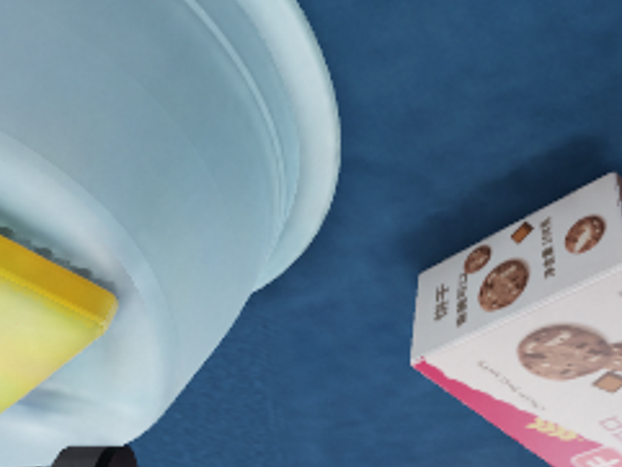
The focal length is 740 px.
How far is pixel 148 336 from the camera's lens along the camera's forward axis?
0.220 metres

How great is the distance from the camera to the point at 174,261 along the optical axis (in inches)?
8.46

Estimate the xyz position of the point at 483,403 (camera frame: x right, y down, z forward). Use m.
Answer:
(0.073, 0.070, 0.307)

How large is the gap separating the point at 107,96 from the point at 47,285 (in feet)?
0.157

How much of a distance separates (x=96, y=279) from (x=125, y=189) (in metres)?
0.024

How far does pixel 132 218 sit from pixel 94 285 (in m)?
0.019

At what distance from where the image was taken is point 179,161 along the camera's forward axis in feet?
0.691

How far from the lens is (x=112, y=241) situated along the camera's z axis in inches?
7.71

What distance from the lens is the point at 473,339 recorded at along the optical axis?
0.908 ft

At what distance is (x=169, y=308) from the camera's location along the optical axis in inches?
8.62

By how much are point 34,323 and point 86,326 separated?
1.3cm

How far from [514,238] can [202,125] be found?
0.447ft

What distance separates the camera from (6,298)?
0.191 m

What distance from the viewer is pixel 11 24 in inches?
7.37

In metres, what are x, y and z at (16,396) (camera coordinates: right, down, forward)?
(-0.078, 0.043, 0.225)

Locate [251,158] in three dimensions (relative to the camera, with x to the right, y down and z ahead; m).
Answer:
(-0.017, -0.024, 0.240)

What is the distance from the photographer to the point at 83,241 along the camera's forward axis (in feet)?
0.633
